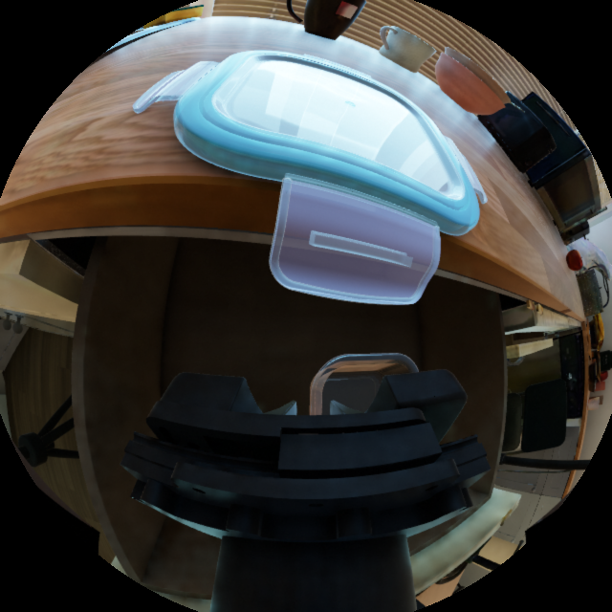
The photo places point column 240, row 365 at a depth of 21.6 centimeters.
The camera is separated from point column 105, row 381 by 8.9 centimeters.
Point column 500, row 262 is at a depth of 8.5 centimeters.
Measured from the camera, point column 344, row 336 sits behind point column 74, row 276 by 17.2 centimeters.
